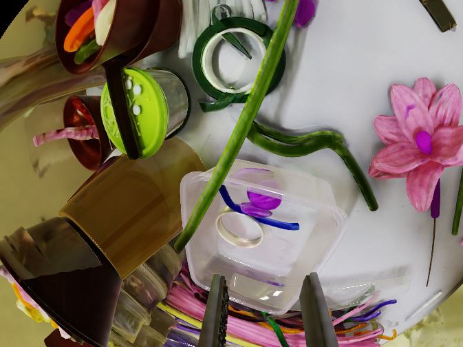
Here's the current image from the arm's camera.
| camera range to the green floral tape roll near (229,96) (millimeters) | 134 |
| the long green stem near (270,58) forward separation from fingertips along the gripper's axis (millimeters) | 52 |
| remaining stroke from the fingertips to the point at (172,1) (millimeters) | 80 |
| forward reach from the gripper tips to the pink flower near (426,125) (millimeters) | 39 |
